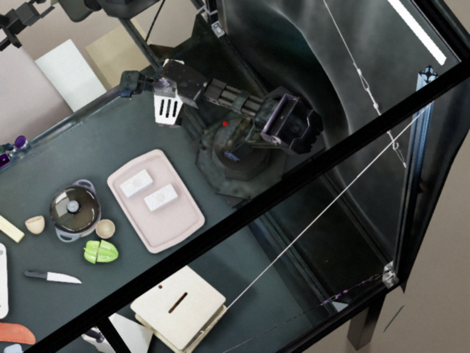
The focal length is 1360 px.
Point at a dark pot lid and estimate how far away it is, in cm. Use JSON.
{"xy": [77, 216], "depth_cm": 306.1}
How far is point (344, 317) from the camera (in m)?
3.046
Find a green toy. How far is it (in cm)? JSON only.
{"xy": [92, 252], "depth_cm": 305.9}
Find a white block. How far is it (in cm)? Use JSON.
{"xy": [150, 200], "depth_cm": 311.7}
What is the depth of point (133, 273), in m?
3.092
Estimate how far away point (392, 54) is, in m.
2.196
